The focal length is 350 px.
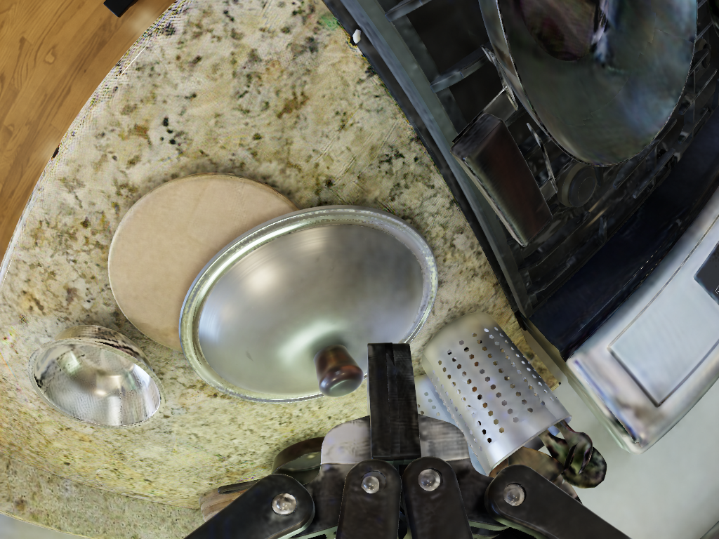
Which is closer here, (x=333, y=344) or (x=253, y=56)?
(x=253, y=56)

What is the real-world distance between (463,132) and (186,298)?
0.233 m

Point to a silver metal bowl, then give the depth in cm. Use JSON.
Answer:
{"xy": [80, 382], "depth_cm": 26.1}

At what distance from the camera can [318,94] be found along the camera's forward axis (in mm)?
215

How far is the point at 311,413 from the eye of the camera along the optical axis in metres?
0.449

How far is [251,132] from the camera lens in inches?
8.45

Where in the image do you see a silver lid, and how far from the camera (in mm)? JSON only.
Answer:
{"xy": [313, 337], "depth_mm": 286}

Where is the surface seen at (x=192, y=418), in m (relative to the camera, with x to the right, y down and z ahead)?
(-0.209, 0.187, 0.373)

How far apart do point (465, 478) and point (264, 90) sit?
0.751 ft

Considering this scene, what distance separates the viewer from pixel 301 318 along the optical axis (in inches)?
10.78

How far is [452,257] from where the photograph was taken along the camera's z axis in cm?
35.8

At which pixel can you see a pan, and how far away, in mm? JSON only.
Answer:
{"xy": [607, 74], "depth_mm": 223}

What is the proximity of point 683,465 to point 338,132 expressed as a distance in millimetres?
642

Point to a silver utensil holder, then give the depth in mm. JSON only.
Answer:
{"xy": [524, 431], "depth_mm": 299}

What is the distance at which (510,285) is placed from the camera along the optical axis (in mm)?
407

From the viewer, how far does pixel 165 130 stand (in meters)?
0.191

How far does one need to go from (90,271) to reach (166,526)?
1.929ft

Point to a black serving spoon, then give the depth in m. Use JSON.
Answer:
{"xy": [595, 478], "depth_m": 0.275}

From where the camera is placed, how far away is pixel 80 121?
0.162 m

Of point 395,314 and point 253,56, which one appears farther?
point 395,314

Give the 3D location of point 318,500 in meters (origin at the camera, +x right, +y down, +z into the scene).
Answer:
(-0.009, 0.050, 0.064)

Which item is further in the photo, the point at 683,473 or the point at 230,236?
the point at 683,473
